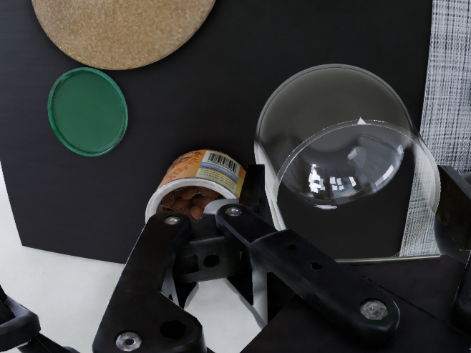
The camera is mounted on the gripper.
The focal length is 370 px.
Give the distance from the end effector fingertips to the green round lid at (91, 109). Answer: 256 millimeters
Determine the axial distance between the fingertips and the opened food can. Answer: 106 millimeters
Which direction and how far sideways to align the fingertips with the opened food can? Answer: 107 millimeters to the left
